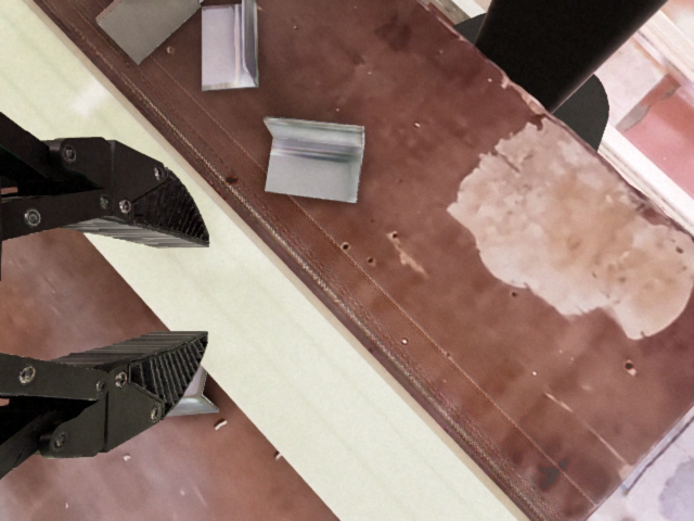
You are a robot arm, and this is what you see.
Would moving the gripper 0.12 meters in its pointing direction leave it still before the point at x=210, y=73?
No.

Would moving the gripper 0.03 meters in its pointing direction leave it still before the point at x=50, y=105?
No.

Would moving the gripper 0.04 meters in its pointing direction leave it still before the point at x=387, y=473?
No.

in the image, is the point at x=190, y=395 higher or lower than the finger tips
Lower.

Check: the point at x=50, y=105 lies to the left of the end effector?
Yes.

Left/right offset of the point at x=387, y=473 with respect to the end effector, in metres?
Right by 0.098 meters.

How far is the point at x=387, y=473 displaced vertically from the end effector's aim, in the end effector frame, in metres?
Down by 0.091 meters.

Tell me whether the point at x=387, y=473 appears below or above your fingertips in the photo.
Below.

